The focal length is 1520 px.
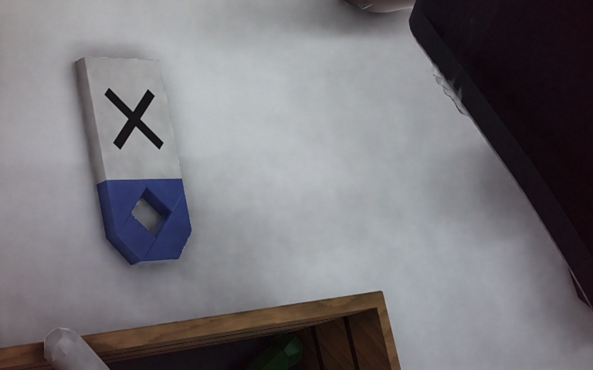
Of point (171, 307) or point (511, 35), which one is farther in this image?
point (171, 307)

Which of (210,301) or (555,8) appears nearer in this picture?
(555,8)

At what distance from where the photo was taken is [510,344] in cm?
46.2

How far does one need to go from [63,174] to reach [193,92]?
5.1cm

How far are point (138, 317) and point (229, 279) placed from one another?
0.032 m

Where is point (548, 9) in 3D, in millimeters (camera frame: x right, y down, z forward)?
(23, -16, 141)

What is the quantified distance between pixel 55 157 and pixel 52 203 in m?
0.012

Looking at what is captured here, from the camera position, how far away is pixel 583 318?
49.1 cm

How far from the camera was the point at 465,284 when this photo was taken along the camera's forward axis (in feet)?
1.493

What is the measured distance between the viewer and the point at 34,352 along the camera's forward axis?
0.301 m

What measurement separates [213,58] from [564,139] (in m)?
0.278

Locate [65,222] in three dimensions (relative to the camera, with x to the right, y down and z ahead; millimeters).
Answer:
(-55, 9, 360)

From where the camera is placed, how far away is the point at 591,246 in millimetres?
116

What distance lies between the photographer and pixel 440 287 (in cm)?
44.7

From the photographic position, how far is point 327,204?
1.389ft

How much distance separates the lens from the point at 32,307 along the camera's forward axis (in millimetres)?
347

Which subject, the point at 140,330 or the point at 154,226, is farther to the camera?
the point at 154,226
